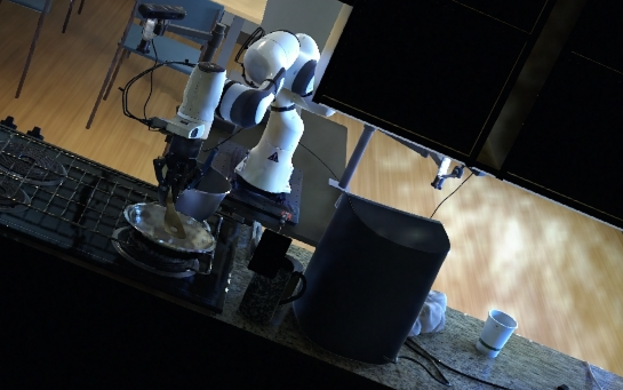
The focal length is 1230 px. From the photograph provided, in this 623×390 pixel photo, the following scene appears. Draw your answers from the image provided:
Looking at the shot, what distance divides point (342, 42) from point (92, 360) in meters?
1.02

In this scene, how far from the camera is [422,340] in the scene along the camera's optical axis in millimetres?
3292

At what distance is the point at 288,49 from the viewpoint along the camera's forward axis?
10.694 ft

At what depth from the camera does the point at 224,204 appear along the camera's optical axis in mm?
3681

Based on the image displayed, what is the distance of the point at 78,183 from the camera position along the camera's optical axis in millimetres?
3257

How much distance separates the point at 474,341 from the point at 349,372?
580 millimetres

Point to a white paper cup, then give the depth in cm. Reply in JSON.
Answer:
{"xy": [494, 323], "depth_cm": 333.4}

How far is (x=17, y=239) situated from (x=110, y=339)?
13.38 inches

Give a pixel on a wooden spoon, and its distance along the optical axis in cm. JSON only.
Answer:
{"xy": [172, 217], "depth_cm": 300.6}

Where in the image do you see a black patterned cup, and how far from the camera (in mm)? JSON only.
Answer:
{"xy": [263, 303], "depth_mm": 2973}

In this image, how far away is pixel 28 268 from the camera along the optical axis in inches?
115.71

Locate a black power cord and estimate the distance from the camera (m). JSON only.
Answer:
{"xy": [564, 389], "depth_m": 3.346}

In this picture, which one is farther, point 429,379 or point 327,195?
point 327,195

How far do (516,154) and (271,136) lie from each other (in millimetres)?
1151

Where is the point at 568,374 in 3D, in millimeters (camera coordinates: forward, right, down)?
(3485, 728, 508)

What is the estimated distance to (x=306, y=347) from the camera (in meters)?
2.99

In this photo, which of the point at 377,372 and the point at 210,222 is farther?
the point at 210,222

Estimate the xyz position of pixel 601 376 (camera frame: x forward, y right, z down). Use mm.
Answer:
(3567, 841, 527)

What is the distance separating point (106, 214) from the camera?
3.12 metres

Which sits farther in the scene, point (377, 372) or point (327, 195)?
point (327, 195)

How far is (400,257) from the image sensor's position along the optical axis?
2.90m

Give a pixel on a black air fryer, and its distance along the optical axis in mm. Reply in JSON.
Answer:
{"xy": [368, 320], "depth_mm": 2956}
